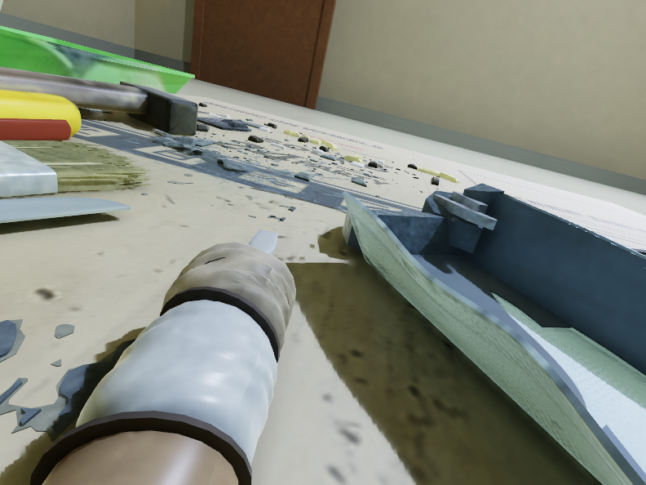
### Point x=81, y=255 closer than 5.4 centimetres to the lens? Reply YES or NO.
NO

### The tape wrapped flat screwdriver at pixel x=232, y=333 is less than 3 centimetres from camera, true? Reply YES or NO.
NO

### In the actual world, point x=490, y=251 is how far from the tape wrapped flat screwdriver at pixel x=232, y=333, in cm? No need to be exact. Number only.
16

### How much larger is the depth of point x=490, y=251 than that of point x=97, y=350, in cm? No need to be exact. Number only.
9

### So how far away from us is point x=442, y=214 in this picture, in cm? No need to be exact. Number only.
18

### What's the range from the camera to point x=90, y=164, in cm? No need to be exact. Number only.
18

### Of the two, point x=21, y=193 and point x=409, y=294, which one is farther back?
point x=21, y=193

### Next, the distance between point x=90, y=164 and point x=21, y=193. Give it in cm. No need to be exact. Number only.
3

